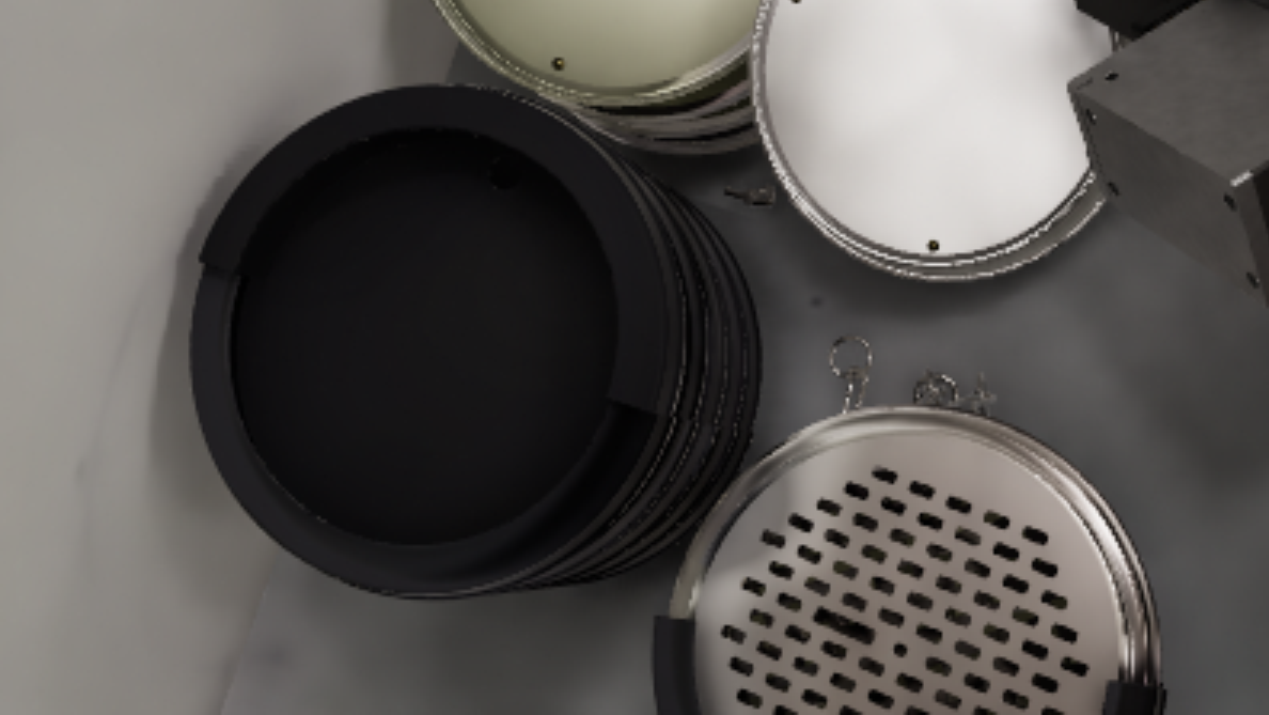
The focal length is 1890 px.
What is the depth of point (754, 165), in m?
0.70
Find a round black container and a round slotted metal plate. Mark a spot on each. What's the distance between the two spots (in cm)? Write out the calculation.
Round black container: pixel (402, 565), depth ≈ 55.5 cm
Round slotted metal plate: pixel (905, 437), depth ≈ 57.7 cm
Gap across the image ≈ 15.3 cm
Depth gap = 57.7 - 55.5 = 2.2 cm
Distance = √(gap across the image² + depth gap²) = √(15.3² + 2.2²) = 15.5 cm
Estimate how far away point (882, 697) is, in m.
0.58
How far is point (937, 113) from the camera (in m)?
0.66
